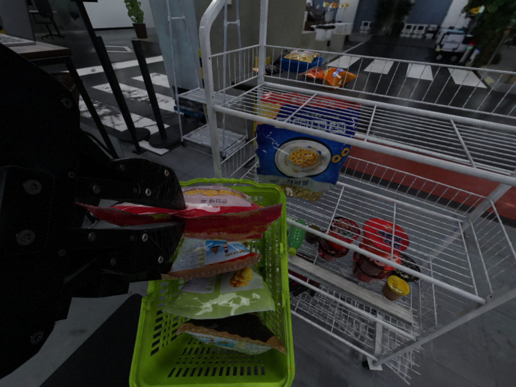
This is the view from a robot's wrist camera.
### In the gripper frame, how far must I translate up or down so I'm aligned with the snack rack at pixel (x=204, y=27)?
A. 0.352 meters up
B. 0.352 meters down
A

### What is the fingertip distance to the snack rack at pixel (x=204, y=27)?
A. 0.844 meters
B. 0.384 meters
B

